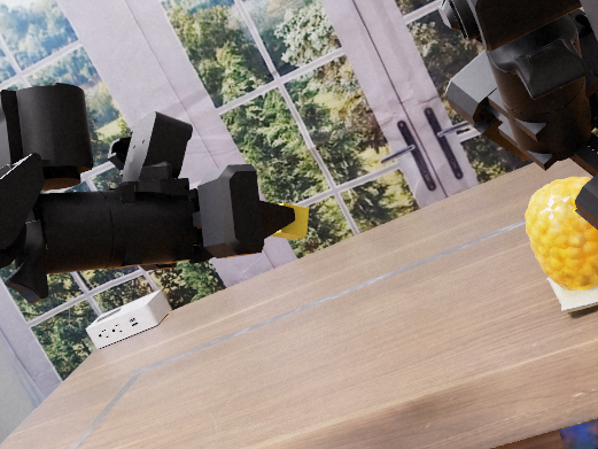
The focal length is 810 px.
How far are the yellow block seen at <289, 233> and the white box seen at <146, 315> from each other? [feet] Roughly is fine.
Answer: approximately 3 feet
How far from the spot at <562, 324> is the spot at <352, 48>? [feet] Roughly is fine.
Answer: approximately 2 feet
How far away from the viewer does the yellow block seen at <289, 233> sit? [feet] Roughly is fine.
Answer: approximately 2 feet
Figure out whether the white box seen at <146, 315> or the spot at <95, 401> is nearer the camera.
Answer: the spot at <95, 401>
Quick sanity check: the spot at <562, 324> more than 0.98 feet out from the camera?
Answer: yes
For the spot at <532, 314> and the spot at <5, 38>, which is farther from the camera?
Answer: the spot at <5, 38>
